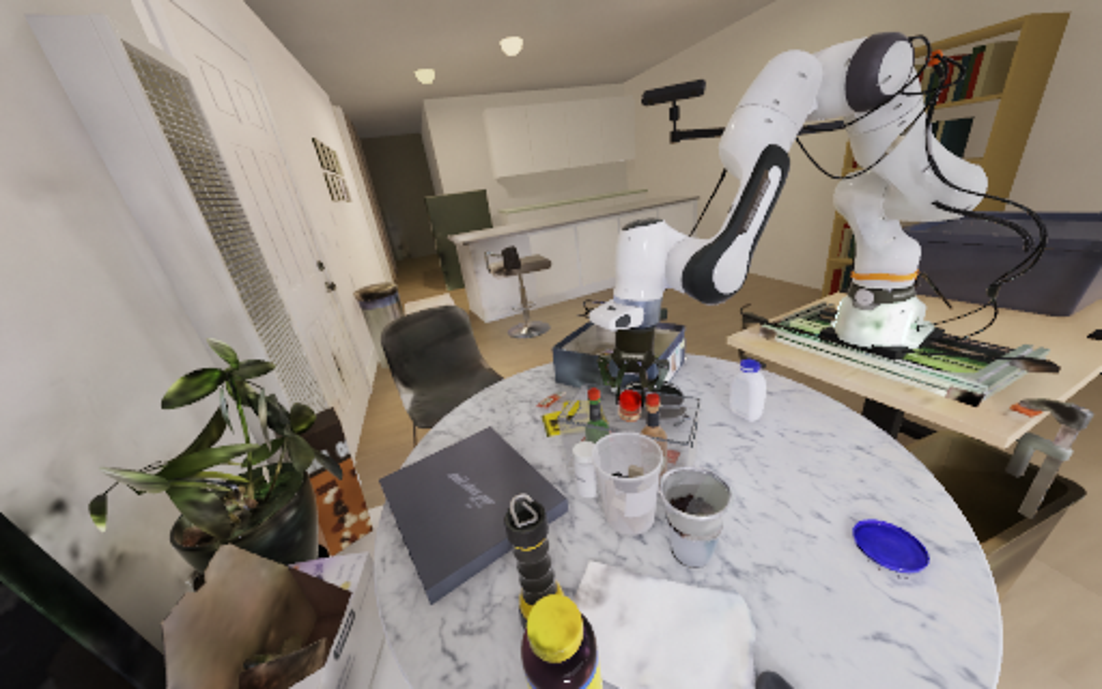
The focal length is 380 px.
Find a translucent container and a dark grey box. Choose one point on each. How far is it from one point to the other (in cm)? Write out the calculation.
Translucent container: at (629, 498), depth ≈ 59.6 cm
Dark grey box: at (459, 483), depth ≈ 76.3 cm
Difference in the image plane ≈ 30.9 cm
Depth difference = 76.3 − 59.6 = 16.7 cm
Distance = √(difference in the image plane² + depth difference²) = √(30.9² + 16.7²) = 35.1 cm
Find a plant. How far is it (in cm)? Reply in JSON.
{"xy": [283, 519], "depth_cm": 65.5}
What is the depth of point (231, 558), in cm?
55.9
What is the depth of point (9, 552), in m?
0.387
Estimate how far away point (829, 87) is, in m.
0.617
